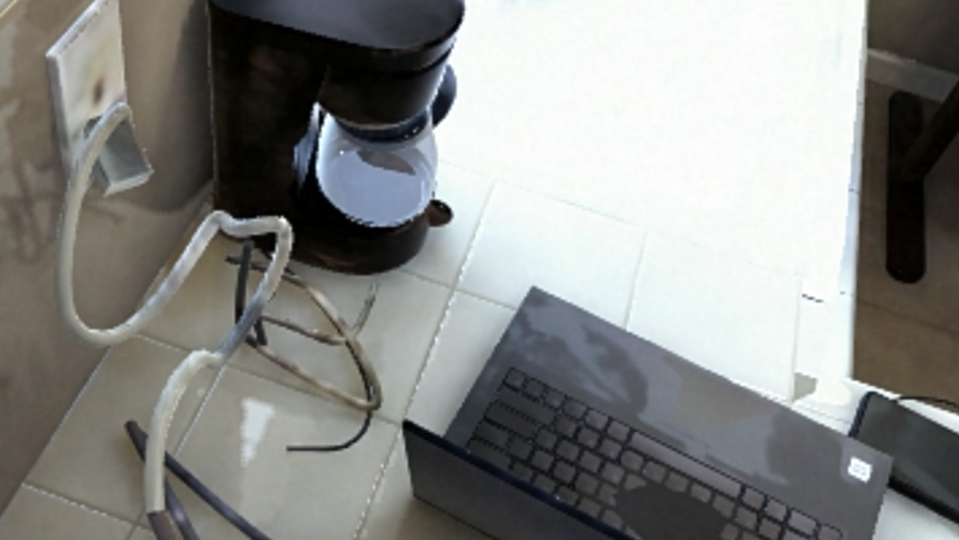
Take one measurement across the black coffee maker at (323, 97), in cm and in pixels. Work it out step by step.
Actual size: about 16.8 cm
Edges: (211, 90), (429, 104)
Size in pixels = sqrt((429 - 211)^2 + (104 - 90)^2) = 218 px
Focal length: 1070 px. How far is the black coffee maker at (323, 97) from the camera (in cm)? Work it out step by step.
Distance = focal length * actual size / size in pixels = 1070 * 16.8 / 218 = 82.5 cm
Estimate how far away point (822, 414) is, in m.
0.920
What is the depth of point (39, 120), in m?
0.615
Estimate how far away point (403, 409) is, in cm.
86.2
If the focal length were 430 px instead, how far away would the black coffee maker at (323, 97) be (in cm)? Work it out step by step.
Distance = focal length * actual size / size in pixels = 430 * 16.8 / 218 = 33.1 cm
